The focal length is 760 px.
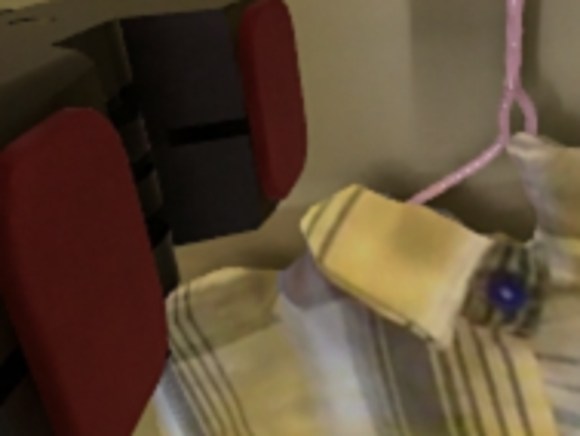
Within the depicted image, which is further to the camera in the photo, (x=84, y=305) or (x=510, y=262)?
(x=510, y=262)

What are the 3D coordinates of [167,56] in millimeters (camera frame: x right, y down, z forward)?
(-18, -24, 129)

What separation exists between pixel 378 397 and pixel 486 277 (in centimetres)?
6.8

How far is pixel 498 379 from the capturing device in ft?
0.829

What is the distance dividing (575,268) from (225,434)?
0.172 m

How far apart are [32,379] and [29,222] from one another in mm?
15

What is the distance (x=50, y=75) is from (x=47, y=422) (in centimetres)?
3.5

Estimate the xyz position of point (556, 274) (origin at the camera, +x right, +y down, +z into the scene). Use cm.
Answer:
(8.5, 1.7, 23.1)

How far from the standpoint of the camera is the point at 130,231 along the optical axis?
9.4 cm

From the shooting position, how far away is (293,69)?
0.515 feet

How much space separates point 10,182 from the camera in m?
0.072

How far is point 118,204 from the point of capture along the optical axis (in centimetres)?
9.1

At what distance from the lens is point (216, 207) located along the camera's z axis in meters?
0.140

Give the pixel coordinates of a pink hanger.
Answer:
(415, 201)

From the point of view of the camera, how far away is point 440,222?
0.250 m

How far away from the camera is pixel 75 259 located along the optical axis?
8.1cm
